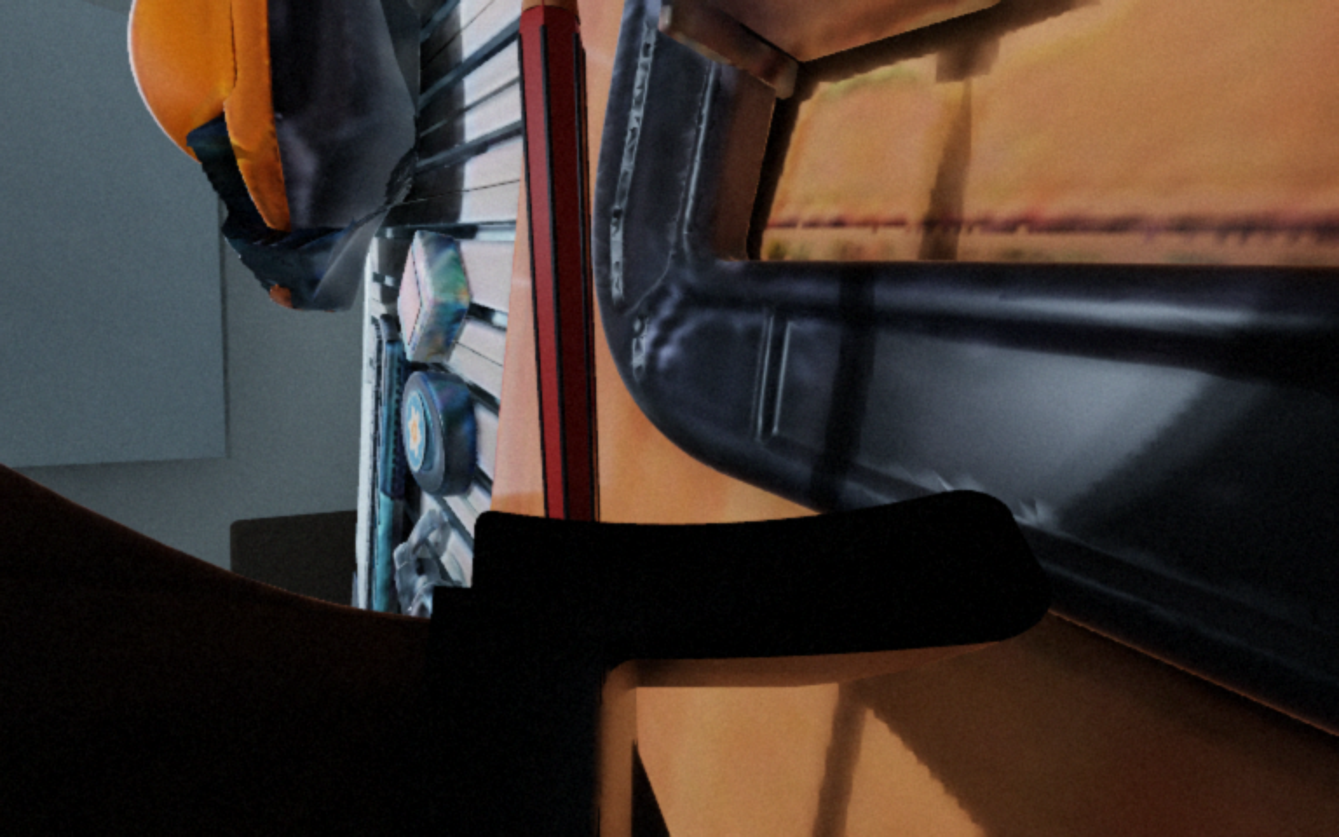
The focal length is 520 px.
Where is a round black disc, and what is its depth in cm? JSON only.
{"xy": [426, 408], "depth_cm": 30.1}
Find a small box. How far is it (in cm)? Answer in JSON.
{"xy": [436, 288], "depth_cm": 29.0}
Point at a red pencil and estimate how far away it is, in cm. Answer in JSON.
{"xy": [551, 96], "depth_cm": 5.4}
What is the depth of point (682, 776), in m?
0.152
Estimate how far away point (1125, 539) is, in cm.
6.2
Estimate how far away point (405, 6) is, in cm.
35.4
